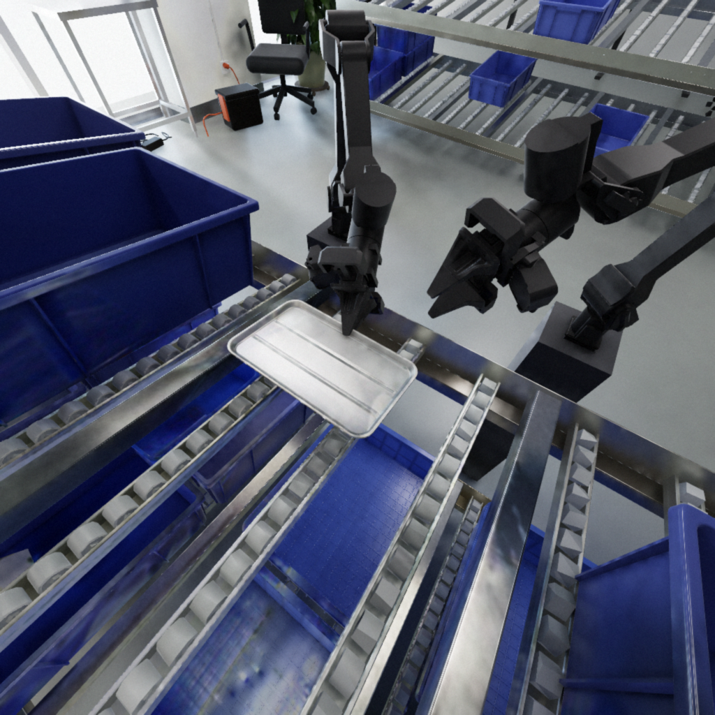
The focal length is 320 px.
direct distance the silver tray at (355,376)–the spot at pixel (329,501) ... 0.64 metres.
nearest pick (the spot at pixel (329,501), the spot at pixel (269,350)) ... The spot at pixel (269,350).
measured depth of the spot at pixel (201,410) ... 0.89 metres.
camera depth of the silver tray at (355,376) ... 0.45 metres.
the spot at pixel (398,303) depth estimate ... 1.79 metres.
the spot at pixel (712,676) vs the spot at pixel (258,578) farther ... The spot at pixel (258,578).
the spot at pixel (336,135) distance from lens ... 0.64 metres.
